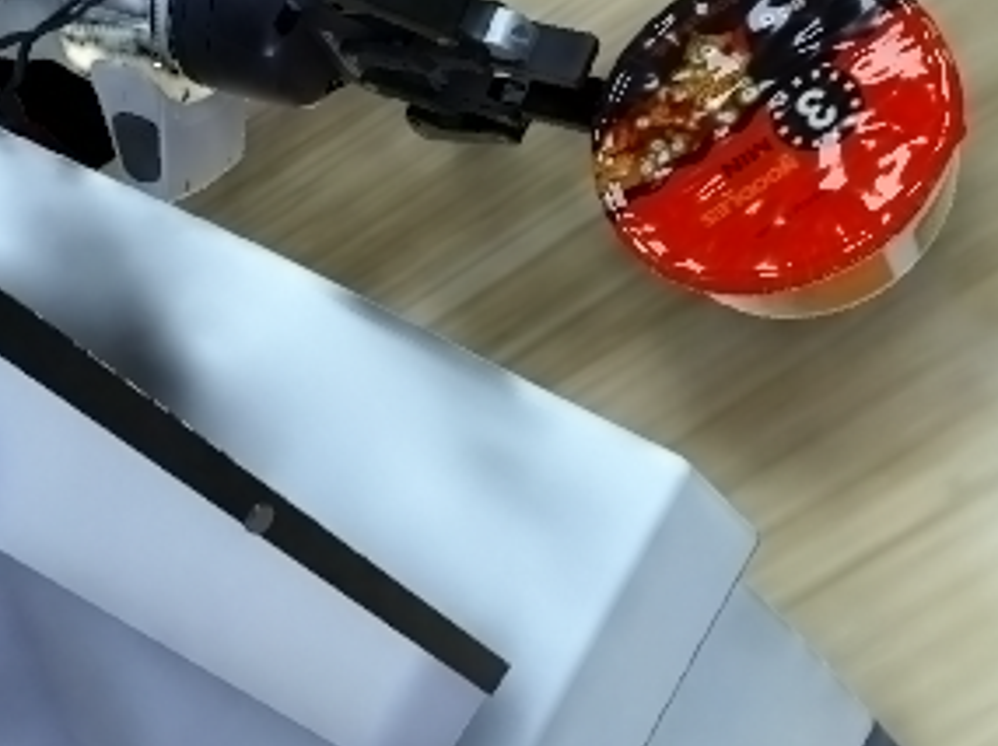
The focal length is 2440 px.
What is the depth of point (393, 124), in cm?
107.8
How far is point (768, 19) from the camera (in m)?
0.94
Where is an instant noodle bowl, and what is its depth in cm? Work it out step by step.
Location: (758, 96)
Opposite edges: (592, 138), (962, 138)
Size in the image = 962 - 592 = 370 px
Actual size: about 14.2 cm
Distance = focal length * actual size / size in the image = 2440 * 14.2 / 370 = 93.6 cm
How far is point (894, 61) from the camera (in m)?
0.91
